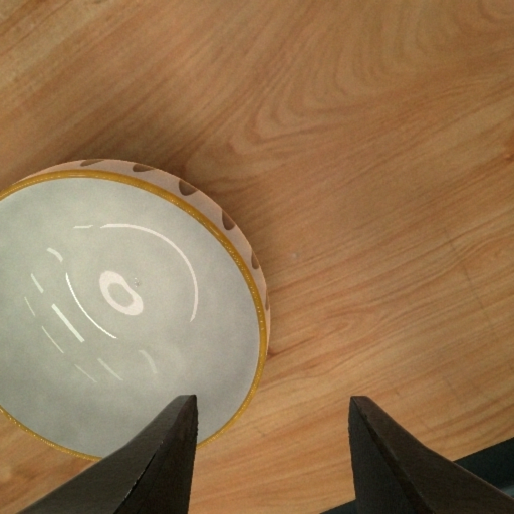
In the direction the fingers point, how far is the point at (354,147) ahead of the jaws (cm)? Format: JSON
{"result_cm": 11}

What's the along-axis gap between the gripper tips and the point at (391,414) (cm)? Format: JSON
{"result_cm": 6}

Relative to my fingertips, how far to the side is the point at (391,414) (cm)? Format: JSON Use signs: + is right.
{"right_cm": 5}

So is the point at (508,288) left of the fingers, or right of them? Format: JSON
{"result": "right"}

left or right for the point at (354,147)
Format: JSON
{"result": "right"}

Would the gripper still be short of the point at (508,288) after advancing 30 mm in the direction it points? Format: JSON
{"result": true}

